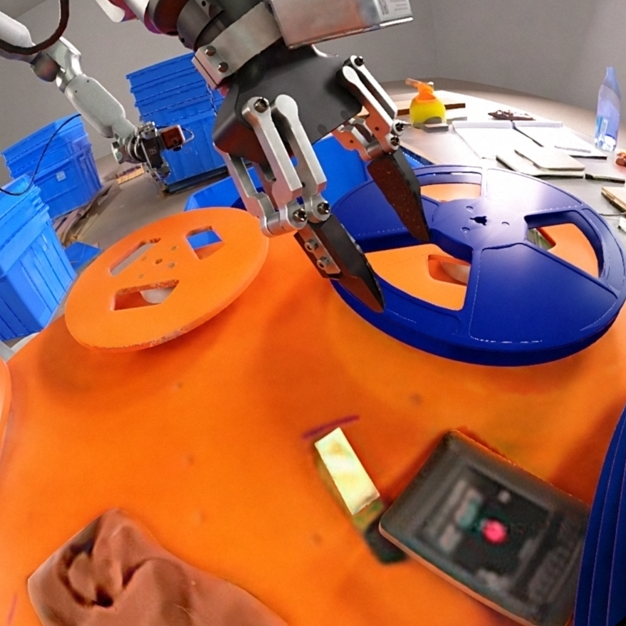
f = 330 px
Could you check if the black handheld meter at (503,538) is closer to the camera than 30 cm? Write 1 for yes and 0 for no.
1
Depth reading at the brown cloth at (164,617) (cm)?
12.2
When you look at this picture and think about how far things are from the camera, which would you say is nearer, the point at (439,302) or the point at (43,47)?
point at (43,47)
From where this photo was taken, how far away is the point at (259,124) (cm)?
10.6
